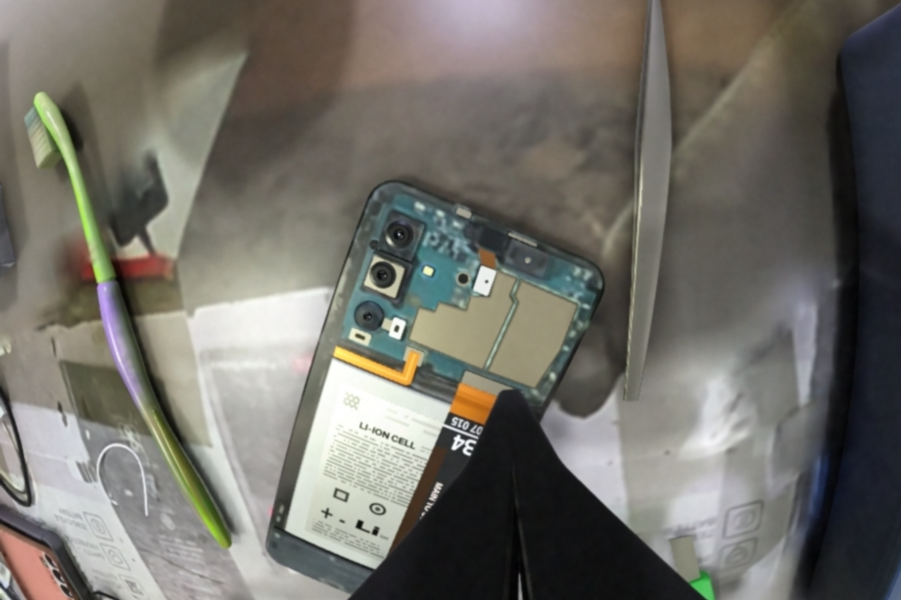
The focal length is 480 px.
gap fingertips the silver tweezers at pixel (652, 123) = 8.5 centimetres.
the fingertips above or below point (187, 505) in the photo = Above.
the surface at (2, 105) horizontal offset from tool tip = Left by 23.5 centimetres.
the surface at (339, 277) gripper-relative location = Left by 5.0 centimetres, up by 1.2 centimetres and forward by 4.1 centimetres.
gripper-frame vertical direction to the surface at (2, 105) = Up.
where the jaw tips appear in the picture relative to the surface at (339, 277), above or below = Below.
